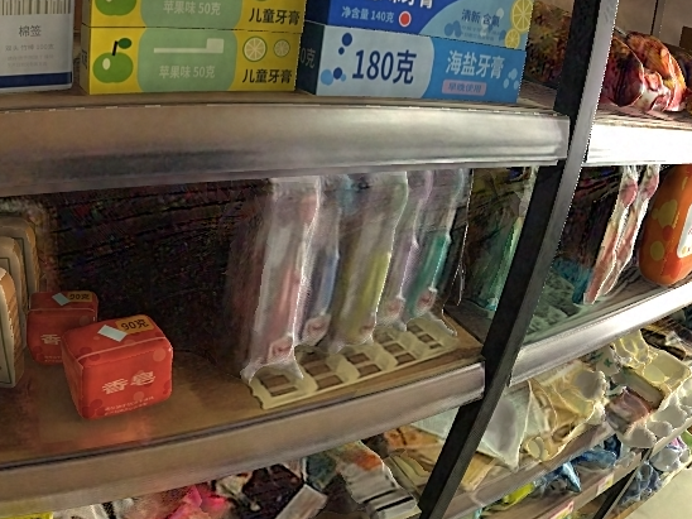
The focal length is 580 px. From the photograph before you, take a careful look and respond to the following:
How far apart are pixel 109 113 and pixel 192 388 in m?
0.300

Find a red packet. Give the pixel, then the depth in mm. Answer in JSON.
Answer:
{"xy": [113, 376], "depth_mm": 434}

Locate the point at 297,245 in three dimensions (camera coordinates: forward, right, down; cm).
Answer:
(47.7, -4.0, -1.1)

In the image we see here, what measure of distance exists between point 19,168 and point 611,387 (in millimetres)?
1060

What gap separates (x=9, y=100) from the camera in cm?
28.4

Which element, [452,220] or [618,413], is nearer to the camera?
[452,220]

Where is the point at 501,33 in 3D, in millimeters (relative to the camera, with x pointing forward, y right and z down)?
(470, 141, -191)

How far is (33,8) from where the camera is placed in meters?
0.281

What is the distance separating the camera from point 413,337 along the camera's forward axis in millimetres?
658

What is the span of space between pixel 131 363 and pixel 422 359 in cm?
31.3

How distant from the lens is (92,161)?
29.2cm

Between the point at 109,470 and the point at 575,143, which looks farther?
the point at 575,143

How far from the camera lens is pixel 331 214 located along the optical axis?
1.677 ft

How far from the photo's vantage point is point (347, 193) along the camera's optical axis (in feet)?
1.647

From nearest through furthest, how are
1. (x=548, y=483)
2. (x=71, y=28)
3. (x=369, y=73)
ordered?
(x=71, y=28), (x=369, y=73), (x=548, y=483)

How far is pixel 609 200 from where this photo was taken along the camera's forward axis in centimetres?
70.5

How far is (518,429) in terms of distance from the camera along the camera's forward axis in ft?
2.874

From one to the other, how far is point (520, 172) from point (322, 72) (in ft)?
1.038
